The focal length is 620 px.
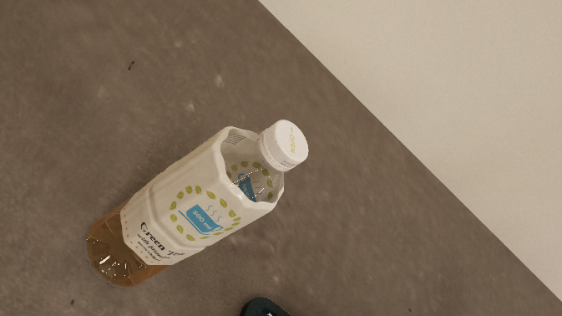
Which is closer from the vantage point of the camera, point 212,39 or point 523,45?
point 212,39

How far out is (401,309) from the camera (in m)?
0.76

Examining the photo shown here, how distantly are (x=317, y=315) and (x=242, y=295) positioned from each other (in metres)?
0.10

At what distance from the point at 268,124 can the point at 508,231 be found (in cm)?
53.3

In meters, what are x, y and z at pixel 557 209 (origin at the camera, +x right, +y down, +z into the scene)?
(0.447, 0.083, 0.998)

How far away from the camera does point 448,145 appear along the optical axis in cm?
95.6

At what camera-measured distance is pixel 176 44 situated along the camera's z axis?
0.69 m

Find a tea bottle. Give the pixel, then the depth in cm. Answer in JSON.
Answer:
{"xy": [129, 236], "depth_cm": 44.8}

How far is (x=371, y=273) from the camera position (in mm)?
752

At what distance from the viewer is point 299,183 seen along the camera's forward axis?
2.400ft

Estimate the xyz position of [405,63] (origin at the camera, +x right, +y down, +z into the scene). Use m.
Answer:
(0.176, -0.134, 0.877)

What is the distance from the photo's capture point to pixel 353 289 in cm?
71.4

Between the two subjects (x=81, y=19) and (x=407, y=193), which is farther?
(x=407, y=193)

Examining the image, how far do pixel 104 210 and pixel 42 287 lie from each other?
89 mm

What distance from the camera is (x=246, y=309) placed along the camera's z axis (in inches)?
22.50

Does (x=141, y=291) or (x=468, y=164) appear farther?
(x=468, y=164)

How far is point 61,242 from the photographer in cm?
48.1
